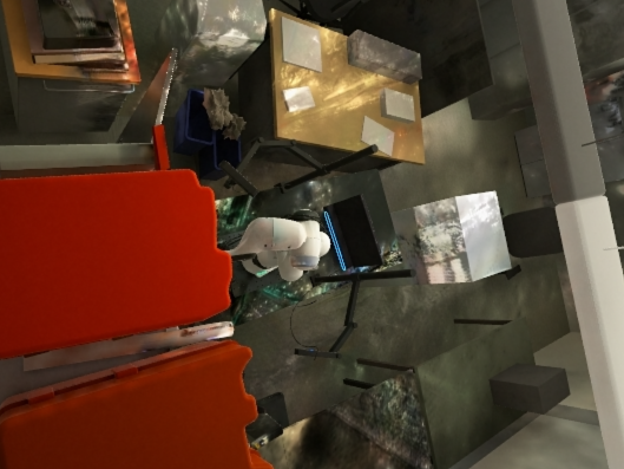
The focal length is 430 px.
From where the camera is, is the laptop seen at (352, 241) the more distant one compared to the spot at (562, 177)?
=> Yes
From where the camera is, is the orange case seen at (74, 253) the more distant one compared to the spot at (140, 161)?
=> No
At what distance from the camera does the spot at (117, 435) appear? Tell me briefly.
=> It's about 80.0 cm away.
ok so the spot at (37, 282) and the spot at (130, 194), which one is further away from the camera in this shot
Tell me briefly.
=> The spot at (130, 194) lies farther out.
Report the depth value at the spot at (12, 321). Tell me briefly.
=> 73.0 cm, roughly.
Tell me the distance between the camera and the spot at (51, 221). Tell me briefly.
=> Roughly 78.8 cm.
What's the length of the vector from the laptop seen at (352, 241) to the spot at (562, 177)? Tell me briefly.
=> 156.5 cm or so.
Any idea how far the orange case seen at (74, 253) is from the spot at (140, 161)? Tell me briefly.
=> Roughly 30.1 cm in a straight line.
